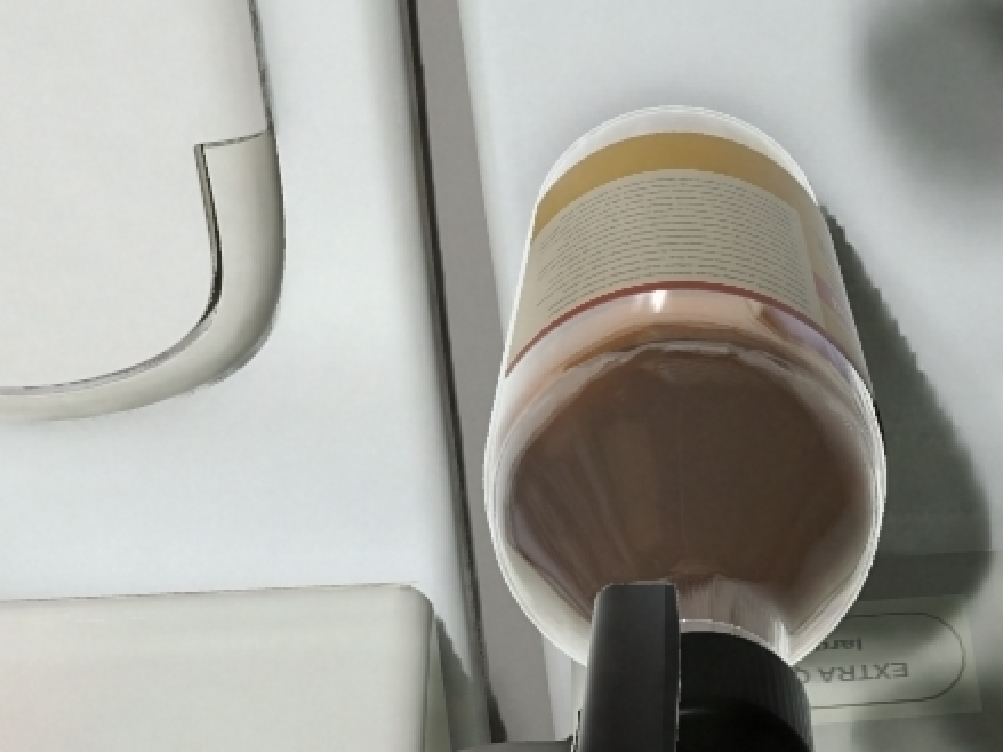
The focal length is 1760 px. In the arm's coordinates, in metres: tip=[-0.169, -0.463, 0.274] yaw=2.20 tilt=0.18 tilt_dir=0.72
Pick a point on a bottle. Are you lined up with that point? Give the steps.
Bottle: pixel (613, 424)
Spot straight below the gripper: (790, 28)
Error right in the picture ≈ -0.034 m
Error up in the picture ≈ -0.023 m
Picture right, in the arm's axes = (cos(yaw), sin(yaw)) = (cos(2.20), sin(2.20)) = (-0.589, 0.808)
Picture up, in the arm's axes = (-sin(yaw), cos(yaw)) = (-0.808, -0.589)
Move = error right × picture right + error up × picture up = -0.034 × (-0.589, 0.808) + (-0.023) × (-0.808, -0.589) = (0.039, -0.014) m
Goal = tip + move = (-0.169, -0.463) + (0.039, -0.014) = (-0.130, -0.477) m
Length of the move = √(0.039² + (-0.014)²) = 0.041 m
Lined up (within 0.02 m)? 0.041 ≥ 0.02, so no
